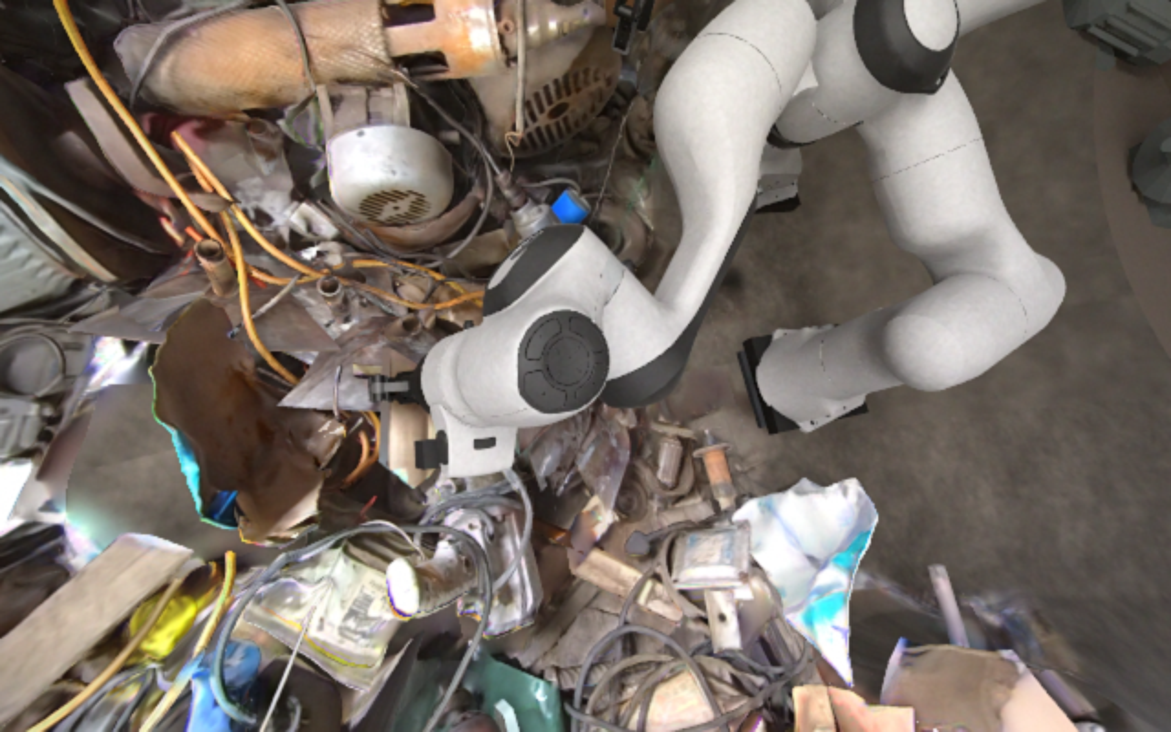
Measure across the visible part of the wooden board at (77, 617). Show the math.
Actual span ≈ 6.5 cm
Edges: (55, 592), (98, 641)
Apparent span = √((98 - 55)² + (641 - 592)²) = 65 px
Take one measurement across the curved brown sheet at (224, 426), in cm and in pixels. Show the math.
Actual span ≈ 20.5 cm
Edges: (155, 359), (321, 520)
Apparent span = √((321 - 155)² + (520 - 359)²) = 231 px
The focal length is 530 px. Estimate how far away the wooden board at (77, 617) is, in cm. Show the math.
Depth = focal length × actual span / apparent span = 530 × 6.5 / 65 = 53.0 cm
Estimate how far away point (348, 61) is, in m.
0.635
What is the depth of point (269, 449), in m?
0.596
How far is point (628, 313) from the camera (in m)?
0.429
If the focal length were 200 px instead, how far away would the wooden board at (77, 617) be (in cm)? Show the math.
Depth = focal length × actual span / apparent span = 200 × 6.5 / 65 = 20.0 cm
